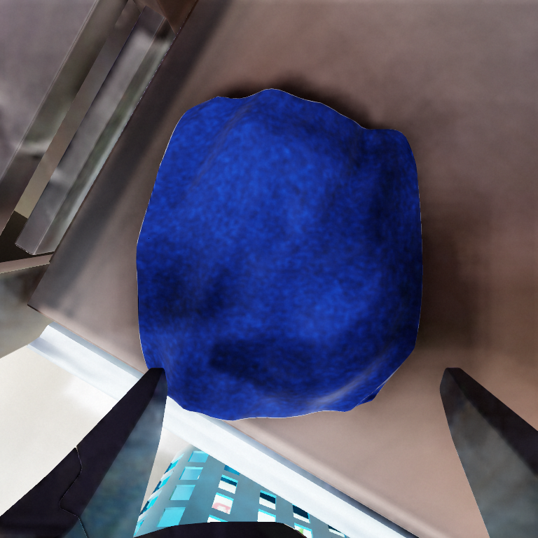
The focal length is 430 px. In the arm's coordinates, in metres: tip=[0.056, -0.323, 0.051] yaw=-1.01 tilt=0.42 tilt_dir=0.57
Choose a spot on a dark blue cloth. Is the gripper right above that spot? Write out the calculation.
Dark blue cloth: pixel (232, 302)
Where the gripper would land: (302, 372)
Offset right in the image ~ -0.023 m
Offset up in the image ~ 0.022 m
Image right, in the arm's axes = (cos(yaw), sin(yaw)) = (cos(-1.01), sin(-1.01)) = (0.532, -0.847)
Image up, in the arm's axes = (-sin(yaw), cos(yaw)) = (0.847, 0.532)
Move = offset right * image right + offset up * image up = -0.023 * (0.532, -0.847) + 0.022 * (0.847, 0.532) = (0.006, 0.031) m
Goal = tip + move = (0.056, -0.323) + (0.006, 0.031) = (0.062, -0.292) m
Distance to move = sqrt(0.006**2 + 0.031**2) = 0.032 m
Lined up (within 0.02 m)? 0.032 >= 0.02, so no
